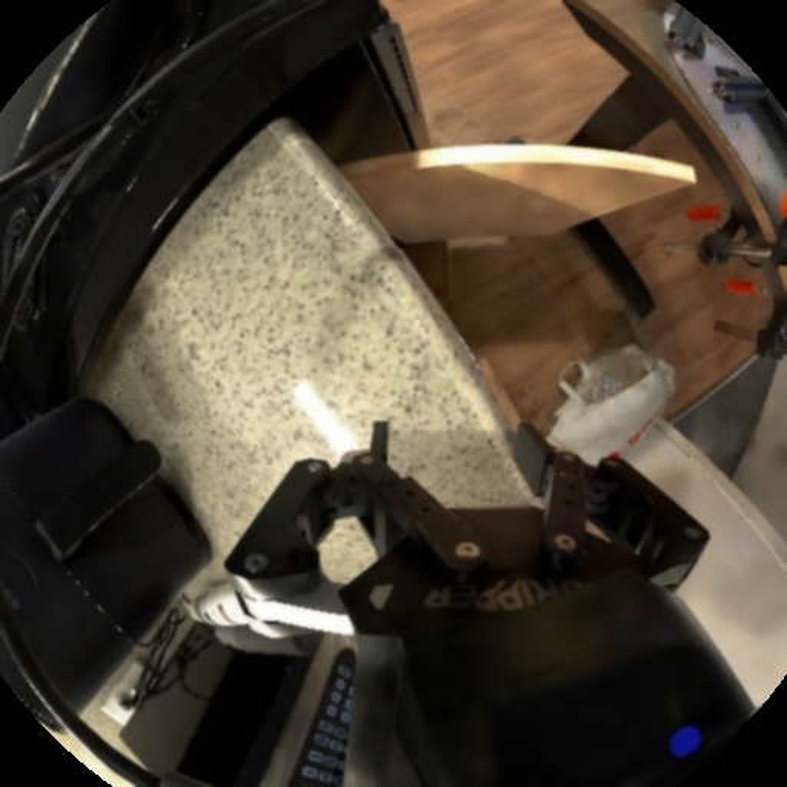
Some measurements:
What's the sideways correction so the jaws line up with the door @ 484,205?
0.100 m right
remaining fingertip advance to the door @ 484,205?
Roughly 0.334 m
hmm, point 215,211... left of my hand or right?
Left
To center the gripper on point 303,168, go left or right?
Left
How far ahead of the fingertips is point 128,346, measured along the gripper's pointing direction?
Roughly 0.089 m
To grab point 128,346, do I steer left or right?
Left
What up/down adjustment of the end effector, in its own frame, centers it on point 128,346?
0.040 m up
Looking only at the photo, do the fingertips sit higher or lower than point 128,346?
Lower
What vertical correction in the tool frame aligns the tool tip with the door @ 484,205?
0.205 m up
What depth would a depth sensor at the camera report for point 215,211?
Roughly 0.190 m
